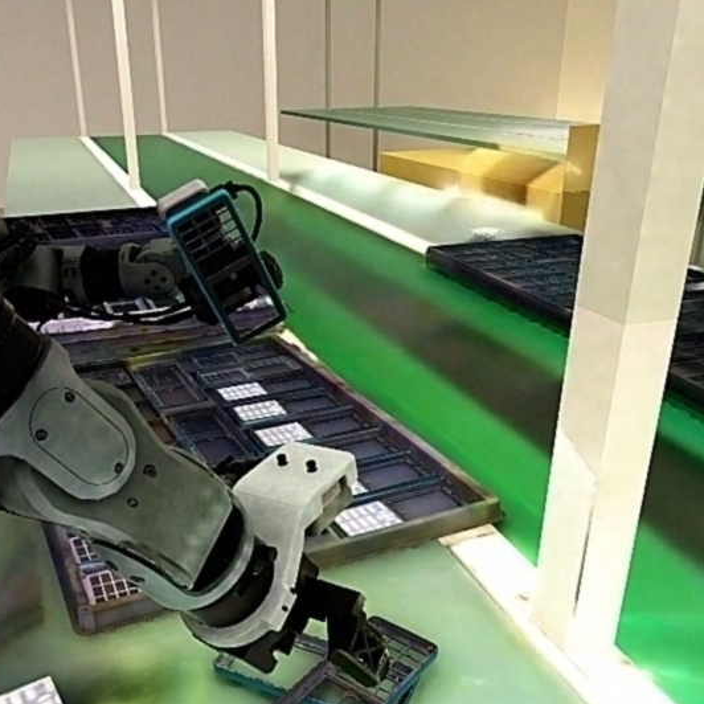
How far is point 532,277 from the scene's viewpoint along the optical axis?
1431 millimetres

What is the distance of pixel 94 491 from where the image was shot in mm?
286

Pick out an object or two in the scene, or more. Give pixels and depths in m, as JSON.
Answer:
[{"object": "white upright post", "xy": [608, 393], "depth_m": 0.473}, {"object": "slotted work tray", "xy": [437, 506], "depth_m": 0.718}]

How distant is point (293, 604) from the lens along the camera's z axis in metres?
0.37

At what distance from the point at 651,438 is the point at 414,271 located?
1.11m

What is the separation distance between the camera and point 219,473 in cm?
44.9

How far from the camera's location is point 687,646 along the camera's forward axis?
560 mm

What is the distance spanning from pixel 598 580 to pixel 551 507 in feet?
0.18

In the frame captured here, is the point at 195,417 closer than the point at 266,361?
Yes

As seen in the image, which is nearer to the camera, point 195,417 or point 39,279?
point 39,279

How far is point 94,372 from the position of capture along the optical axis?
3.289ft

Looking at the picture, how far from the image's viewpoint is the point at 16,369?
0.27m

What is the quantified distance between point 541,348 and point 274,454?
2.591 ft

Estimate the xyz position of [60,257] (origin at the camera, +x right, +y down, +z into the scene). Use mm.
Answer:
(-313, -101, 824)

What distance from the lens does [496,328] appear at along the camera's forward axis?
4.070 ft

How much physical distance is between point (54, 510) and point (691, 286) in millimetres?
1312

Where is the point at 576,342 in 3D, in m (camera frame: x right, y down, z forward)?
(0.139, -0.006, 0.496)

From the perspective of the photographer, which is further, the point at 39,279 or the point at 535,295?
the point at 535,295
